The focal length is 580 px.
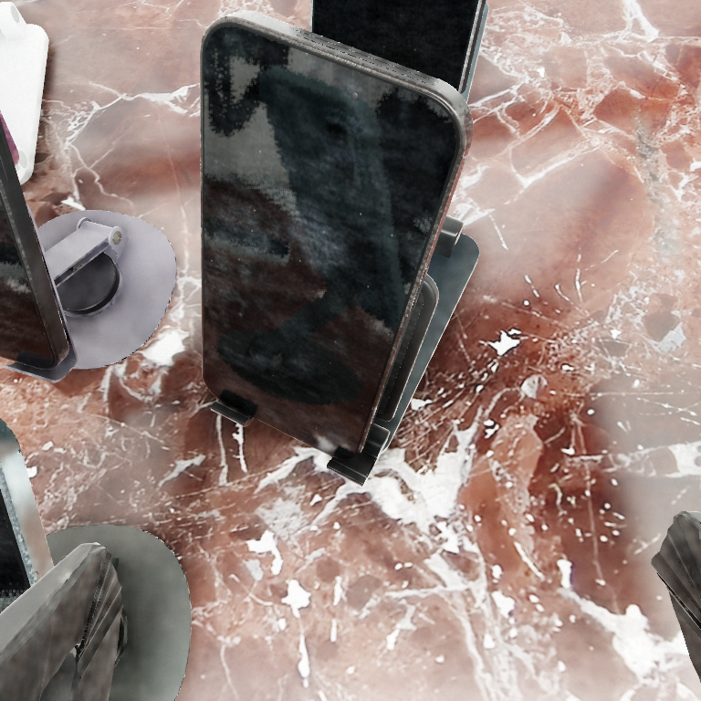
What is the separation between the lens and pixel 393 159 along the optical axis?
14.2 centimetres

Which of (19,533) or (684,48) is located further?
(684,48)

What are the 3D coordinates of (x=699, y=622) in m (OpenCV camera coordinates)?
(0.054, 0.042, 0.091)

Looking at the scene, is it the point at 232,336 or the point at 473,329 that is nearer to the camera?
the point at 232,336

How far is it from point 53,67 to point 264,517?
11.06 inches

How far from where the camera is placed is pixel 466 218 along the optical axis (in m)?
0.294

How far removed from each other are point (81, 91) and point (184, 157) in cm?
7.7

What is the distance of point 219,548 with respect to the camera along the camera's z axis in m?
0.241

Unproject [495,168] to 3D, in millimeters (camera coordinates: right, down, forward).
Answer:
(75, -95, 304)

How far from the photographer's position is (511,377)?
264 millimetres

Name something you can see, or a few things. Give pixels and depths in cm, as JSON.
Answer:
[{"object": "gray phone stand", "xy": [116, 265], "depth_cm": 28.2}]

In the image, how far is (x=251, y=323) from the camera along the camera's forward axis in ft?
0.663

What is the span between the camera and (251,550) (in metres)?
0.240

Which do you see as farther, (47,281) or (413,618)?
(413,618)

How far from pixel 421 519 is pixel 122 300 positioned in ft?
0.560

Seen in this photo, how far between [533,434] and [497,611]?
7.4 centimetres

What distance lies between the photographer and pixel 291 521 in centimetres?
24.4

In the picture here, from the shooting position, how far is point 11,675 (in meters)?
0.070
